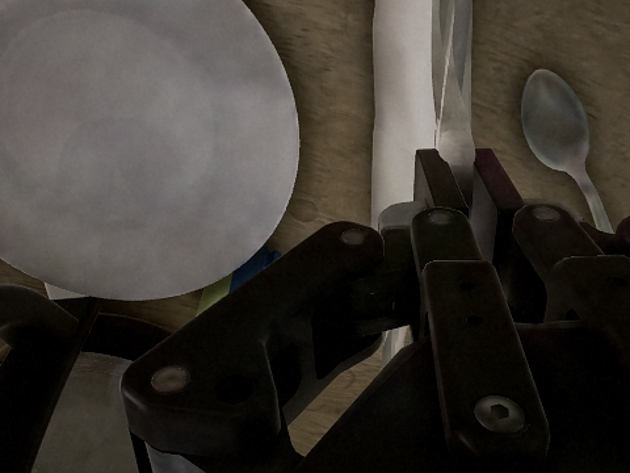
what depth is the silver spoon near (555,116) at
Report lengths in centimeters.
approximately 27.7cm
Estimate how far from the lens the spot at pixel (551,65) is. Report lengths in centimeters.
approximately 26.7cm
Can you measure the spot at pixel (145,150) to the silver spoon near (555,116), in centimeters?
approximately 18.5cm
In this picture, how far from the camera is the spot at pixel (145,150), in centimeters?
approximately 28.6cm
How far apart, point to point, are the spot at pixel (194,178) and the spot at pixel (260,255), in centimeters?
approximately 5.0cm
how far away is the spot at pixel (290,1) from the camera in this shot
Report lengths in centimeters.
approximately 25.6cm
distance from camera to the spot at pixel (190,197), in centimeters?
approximately 29.8cm
